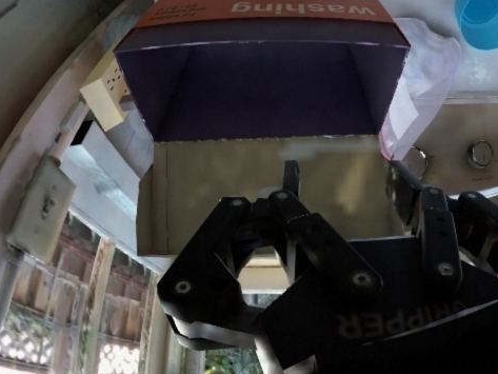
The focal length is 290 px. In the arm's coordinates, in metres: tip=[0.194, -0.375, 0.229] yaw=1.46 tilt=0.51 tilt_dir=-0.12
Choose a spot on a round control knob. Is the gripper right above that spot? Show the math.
Round control knob: at (476, 158)
Spot straight below the gripper: (313, 4)
Offset right in the image ≈ 0.303 m
Offset up in the image ≈ -0.211 m
Image right, in the arm's axes = (cos(yaw), sin(yaw)) = (cos(1.46), sin(1.46)) = (0.111, 0.994)
Image up, in the arm's axes = (-sin(yaw), cos(yaw)) = (-0.994, 0.111)
Move = offset right × image right + offset up × image up = 0.303 × (0.111, 0.994) + (-0.211) × (-0.994, 0.111) = (0.243, 0.278) m
New position = tip + move = (0.194, -0.375) + (0.243, 0.278) = (0.437, -0.097) m
Distance to move = √(0.243² + 0.278²) = 0.369 m
Lined up (within 0.02 m)? 0.369 ≥ 0.02, so no
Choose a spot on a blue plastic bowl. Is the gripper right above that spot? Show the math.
Blue plastic bowl: at (483, 18)
Spot straight below the gripper: (313, 4)
Offset right in the image ≈ 0.281 m
Offset up in the image ≈ -0.004 m
Image right, in the arm's axes = (cos(yaw), sin(yaw)) = (cos(1.46), sin(1.46)) = (0.111, 0.994)
Image up, in the arm's axes = (-sin(yaw), cos(yaw)) = (-0.994, 0.111)
Move = offset right × image right + offset up × image up = 0.281 × (0.111, 0.994) + (-0.004) × (-0.994, 0.111) = (0.035, 0.279) m
New position = tip + move = (0.194, -0.375) + (0.035, 0.279) = (0.229, -0.096) m
Distance to move = √(0.035² + 0.279²) = 0.281 m
Lined up (within 0.02 m)? 0.281 ≥ 0.02, so no
